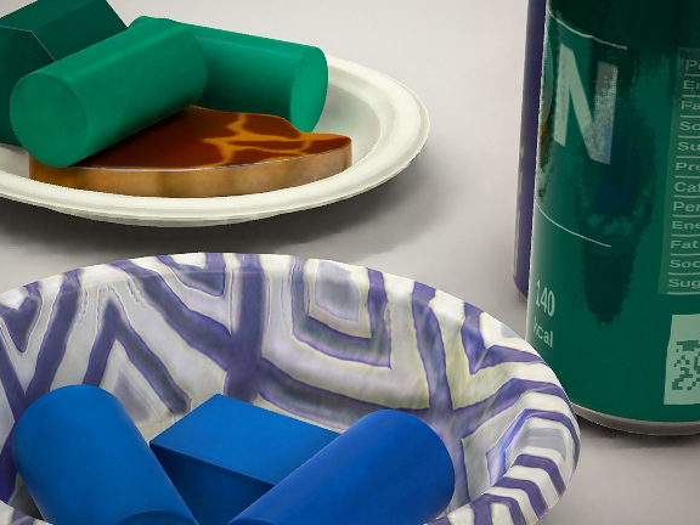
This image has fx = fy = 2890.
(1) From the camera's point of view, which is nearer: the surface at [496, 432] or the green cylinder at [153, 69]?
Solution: surface at [496, 432]
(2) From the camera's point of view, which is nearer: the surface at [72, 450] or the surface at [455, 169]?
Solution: surface at [72, 450]
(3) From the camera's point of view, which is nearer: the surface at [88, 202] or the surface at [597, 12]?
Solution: surface at [597, 12]
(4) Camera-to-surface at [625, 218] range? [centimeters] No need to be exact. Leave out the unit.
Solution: 68
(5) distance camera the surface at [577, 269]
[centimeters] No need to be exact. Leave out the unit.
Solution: 70
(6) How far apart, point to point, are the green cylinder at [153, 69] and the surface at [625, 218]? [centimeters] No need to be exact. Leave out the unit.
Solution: 20
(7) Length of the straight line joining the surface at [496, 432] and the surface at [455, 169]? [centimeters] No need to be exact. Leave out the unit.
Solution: 23
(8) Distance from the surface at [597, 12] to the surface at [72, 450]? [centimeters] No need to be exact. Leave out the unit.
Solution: 16
